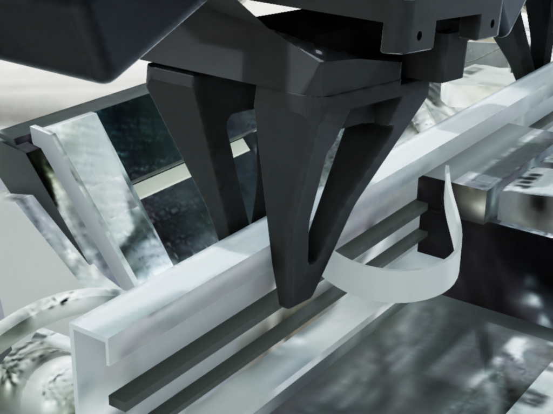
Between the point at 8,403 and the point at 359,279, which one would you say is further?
the point at 359,279

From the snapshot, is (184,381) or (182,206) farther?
(182,206)

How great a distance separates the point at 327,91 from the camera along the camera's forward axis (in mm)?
268

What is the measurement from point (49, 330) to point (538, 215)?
0.604 ft

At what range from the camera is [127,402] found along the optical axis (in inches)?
10.87

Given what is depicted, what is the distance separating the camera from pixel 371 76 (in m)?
0.285

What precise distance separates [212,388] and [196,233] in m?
0.105

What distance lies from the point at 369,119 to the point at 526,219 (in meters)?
0.113

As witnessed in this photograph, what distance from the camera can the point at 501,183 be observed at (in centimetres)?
40.1

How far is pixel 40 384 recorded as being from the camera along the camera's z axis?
0.287 m

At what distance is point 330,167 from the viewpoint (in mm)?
479

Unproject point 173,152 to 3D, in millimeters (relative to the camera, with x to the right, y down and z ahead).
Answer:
(-42, -22, 415)

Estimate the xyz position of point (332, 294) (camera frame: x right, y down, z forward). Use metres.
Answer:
(0.020, 0.031, 0.364)

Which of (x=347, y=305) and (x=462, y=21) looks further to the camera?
(x=347, y=305)

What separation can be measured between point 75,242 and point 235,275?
8.4 centimetres

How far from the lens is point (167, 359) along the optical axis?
0.296m

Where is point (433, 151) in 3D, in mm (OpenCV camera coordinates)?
(59, -21, 388)

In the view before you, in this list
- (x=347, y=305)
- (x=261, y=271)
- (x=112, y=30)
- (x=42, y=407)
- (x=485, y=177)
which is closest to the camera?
(x=112, y=30)

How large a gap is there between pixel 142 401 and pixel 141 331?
37 millimetres

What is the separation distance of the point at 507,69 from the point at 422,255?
18.3cm

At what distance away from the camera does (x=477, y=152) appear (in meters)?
0.430

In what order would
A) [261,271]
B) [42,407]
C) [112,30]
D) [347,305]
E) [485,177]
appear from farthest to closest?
1. [485,177]
2. [347,305]
3. [261,271]
4. [42,407]
5. [112,30]

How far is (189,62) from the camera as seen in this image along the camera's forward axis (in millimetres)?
287
